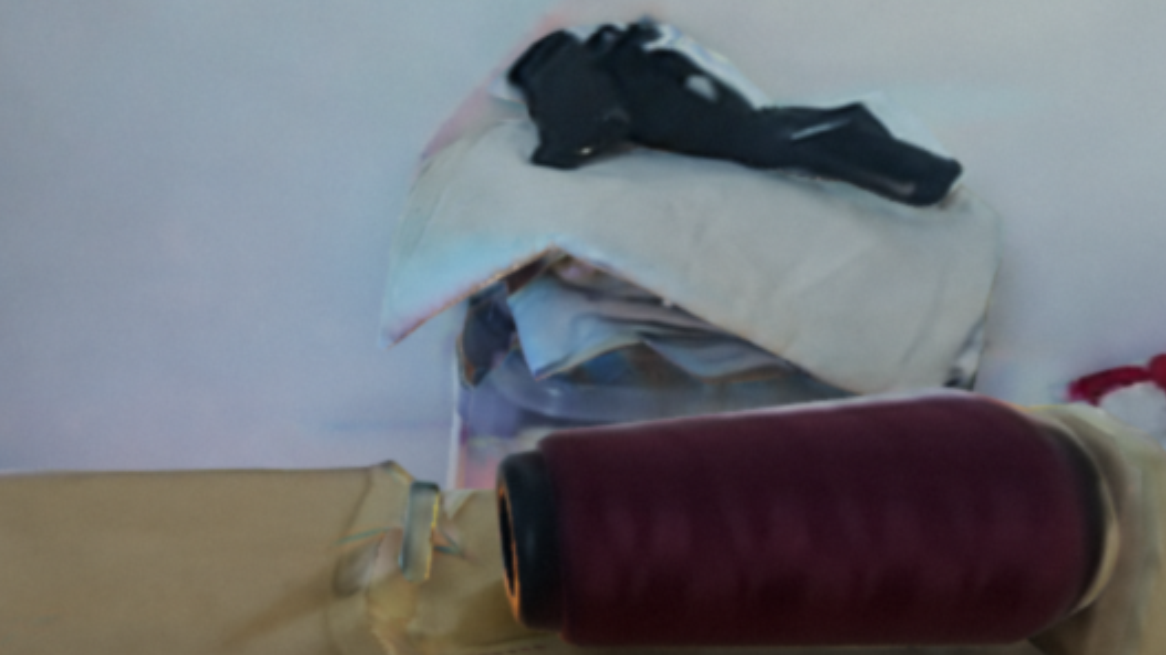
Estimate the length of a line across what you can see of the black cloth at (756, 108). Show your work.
Actual size ~ 20.9 cm
Edges: (515, 61), (944, 146)
Apparent size = sqrt((944 - 515)**2 + (146 - 61)**2) = 437 px
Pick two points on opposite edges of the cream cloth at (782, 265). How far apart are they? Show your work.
Actual size ~ 26.0 cm
Edges: (394, 230), (992, 285)
Apparent size = sqrt((992 - 394)**2 + (285 - 230)**2) = 601 px
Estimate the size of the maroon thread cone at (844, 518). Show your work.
Actual size ~ 12.0 cm
Edges: (497, 525), (1112, 513)
Apparent size = sqrt((1112 - 497)**2 + (525 - 513)**2) = 615 px
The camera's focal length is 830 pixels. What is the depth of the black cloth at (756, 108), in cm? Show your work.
Depth = focal length * actual size / apparent size = 830 * 20.9 / 437 = 39.7 cm
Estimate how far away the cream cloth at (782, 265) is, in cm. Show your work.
Depth = focal length * actual size / apparent size = 830 * 26.0 / 601 = 35.9 cm
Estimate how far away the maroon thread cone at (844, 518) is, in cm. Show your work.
Depth = focal length * actual size / apparent size = 830 * 12.0 / 615 = 16.2 cm
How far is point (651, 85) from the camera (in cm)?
41.8
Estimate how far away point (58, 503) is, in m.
0.20
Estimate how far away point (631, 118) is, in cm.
41.1
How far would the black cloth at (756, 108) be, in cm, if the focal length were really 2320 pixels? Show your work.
Depth = focal length * actual size / apparent size = 2320 * 20.9 / 437 = 111.0 cm
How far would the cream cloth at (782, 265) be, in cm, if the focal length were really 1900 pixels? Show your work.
Depth = focal length * actual size / apparent size = 1900 * 26.0 / 601 = 82.2 cm
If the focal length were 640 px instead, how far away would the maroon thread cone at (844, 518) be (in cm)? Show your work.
Depth = focal length * actual size / apparent size = 640 * 12.0 / 615 = 12.5 cm
